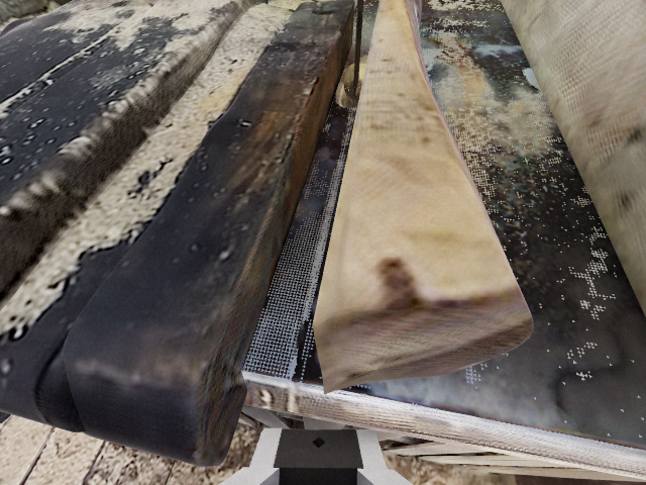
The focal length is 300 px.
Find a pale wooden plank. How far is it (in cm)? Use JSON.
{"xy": [418, 270], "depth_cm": 9.0}
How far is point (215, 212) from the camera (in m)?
0.193
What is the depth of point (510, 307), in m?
0.085
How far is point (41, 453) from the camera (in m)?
0.957
